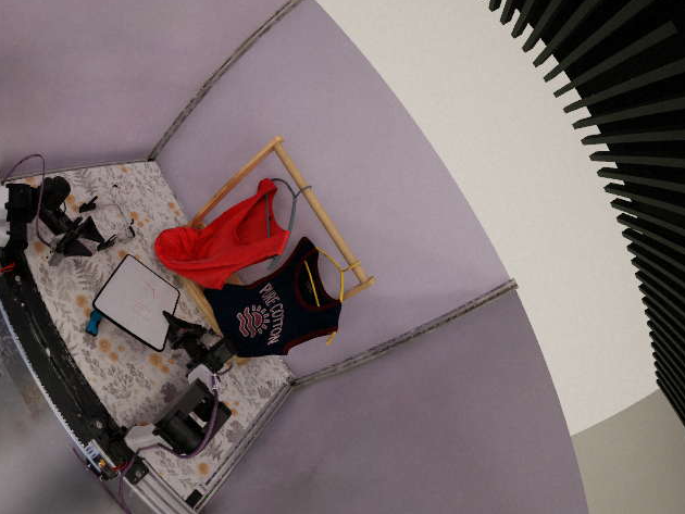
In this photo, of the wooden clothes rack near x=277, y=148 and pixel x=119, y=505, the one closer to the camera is pixel x=119, y=505.
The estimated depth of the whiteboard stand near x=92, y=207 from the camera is 86.9 cm.
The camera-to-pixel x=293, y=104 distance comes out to 101.7 cm.
